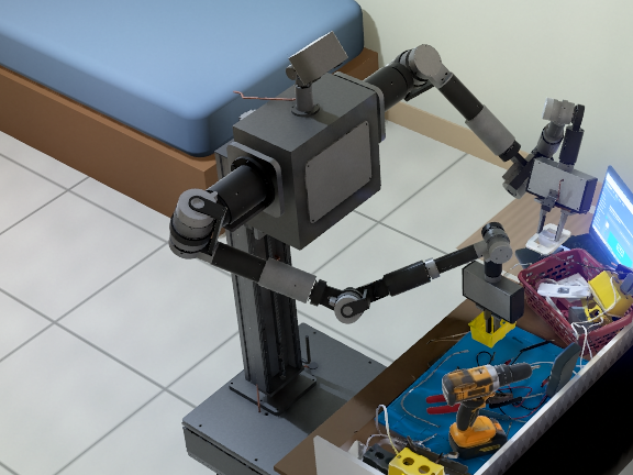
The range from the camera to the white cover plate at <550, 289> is 12.0 feet.
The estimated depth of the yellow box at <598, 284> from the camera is 11.8 feet.
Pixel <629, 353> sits 11.8 feet from the camera.
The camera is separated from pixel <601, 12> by 16.3 feet.
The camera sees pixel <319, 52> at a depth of 11.1 feet.
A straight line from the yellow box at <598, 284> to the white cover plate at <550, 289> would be 0.4 feet long.
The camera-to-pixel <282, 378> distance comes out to 13.8 feet.
